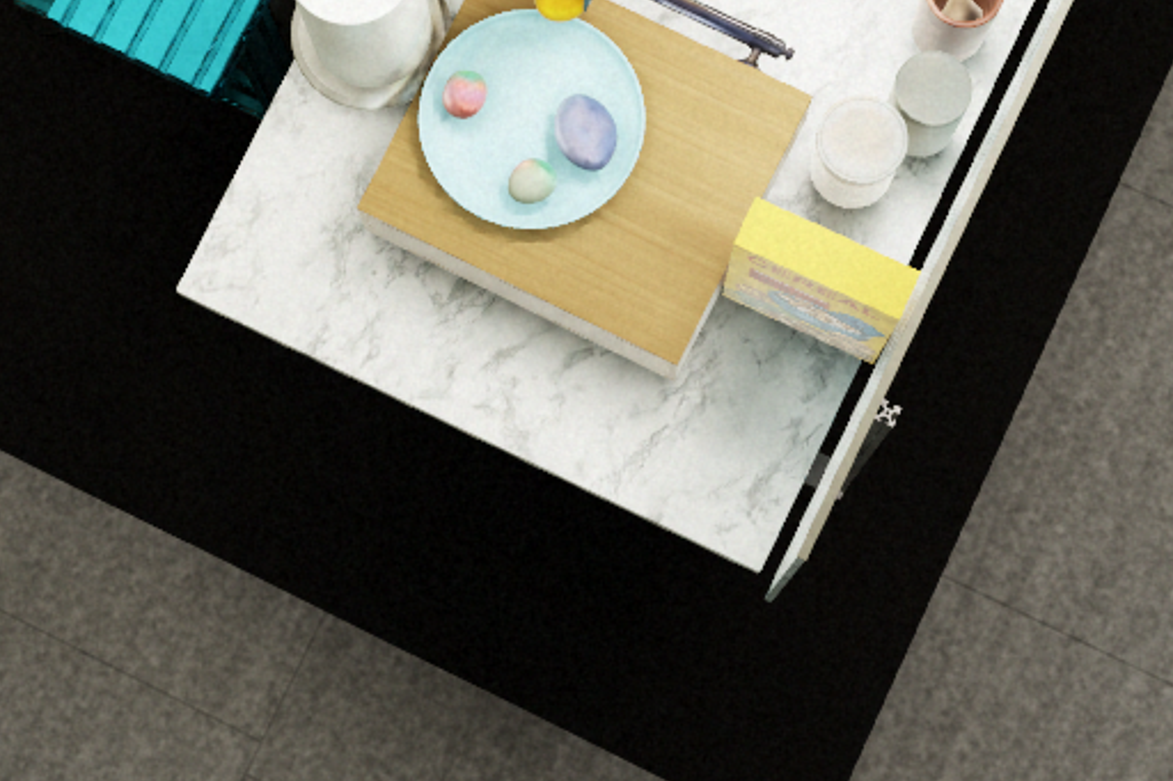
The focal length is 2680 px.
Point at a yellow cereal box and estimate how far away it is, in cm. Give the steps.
Position in the image: (857, 296)
Endpoints: (733, 243), (900, 319)
Apparent size = sqrt((900 - 733)**2 + (319 - 243)**2) = 183 px
True size ~ 18.7 cm
Distance from the camera = focal length * true size / apparent size = 2680 * 18.7 / 183 = 273.9 cm
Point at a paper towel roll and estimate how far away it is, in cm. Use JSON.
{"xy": [363, 33], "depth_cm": 289.6}
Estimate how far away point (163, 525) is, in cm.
373.2
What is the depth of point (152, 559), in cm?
372.5
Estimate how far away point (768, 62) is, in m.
3.118
